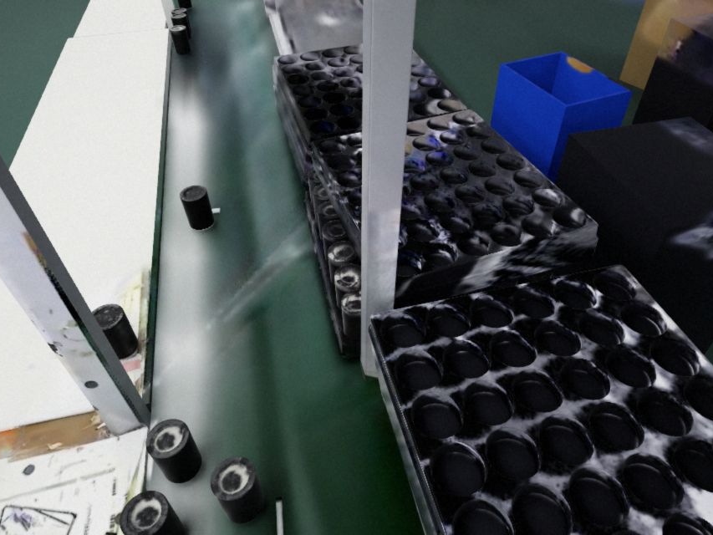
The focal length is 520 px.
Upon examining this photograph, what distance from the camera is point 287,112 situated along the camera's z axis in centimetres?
144.3

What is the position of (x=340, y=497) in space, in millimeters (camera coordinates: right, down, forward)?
(-24, 347, 780)

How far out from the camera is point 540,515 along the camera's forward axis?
569 mm

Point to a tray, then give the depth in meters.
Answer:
(547,257), 0.945 meters

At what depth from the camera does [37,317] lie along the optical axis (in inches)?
25.70

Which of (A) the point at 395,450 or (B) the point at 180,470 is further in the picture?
(A) the point at 395,450

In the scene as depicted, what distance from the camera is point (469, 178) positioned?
1087mm

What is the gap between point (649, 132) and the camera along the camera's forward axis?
1580 millimetres

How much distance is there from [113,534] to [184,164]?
989mm

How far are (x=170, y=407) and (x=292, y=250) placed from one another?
43.7 centimetres

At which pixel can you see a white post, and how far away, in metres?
[10, 214], 0.551 metres

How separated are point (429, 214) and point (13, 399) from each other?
80.8cm

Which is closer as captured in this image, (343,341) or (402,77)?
(402,77)

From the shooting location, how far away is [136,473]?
80.7 cm

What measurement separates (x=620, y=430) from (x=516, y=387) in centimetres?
13.3

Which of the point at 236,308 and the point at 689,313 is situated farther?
the point at 689,313

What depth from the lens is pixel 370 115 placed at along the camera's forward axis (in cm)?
56.7

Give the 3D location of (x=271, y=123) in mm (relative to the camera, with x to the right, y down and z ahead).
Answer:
(-265, -449, 1617)

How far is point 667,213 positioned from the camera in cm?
129.3
